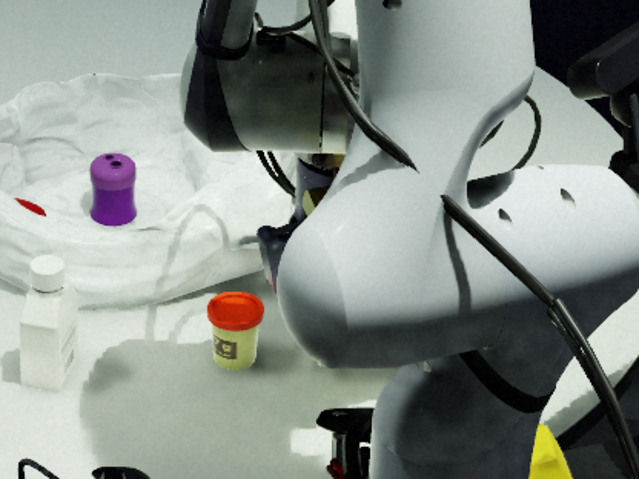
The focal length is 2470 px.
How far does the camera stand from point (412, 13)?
1522 mm

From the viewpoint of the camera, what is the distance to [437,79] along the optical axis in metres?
1.528

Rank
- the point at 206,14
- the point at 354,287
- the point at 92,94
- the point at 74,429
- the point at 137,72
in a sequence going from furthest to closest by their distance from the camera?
the point at 137,72, the point at 92,94, the point at 74,429, the point at 206,14, the point at 354,287

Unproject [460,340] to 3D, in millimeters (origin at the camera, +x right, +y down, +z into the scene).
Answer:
(89, 64, 1572)

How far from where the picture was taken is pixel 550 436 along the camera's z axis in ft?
6.297

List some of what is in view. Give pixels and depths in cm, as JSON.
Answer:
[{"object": "white bottle", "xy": [43, 309], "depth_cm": 211.8}, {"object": "purple container", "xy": [120, 208], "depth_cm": 236.1}, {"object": "orange lidded container", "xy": [229, 350], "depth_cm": 217.6}]

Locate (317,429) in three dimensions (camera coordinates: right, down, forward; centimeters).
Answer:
(-0.2, 16.3, 212.5)

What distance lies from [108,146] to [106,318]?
25.7 centimetres

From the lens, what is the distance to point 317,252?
1.543m

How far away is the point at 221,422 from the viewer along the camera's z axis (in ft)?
6.980

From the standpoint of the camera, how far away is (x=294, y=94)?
75.38 inches

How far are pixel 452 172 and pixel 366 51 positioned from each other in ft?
0.315

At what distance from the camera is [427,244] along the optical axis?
1.536 meters

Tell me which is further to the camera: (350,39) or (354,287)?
(350,39)

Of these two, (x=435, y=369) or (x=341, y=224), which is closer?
(x=341, y=224)

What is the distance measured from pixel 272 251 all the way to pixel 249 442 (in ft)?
0.541

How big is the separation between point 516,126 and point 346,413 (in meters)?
0.687

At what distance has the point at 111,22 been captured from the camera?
271.2cm
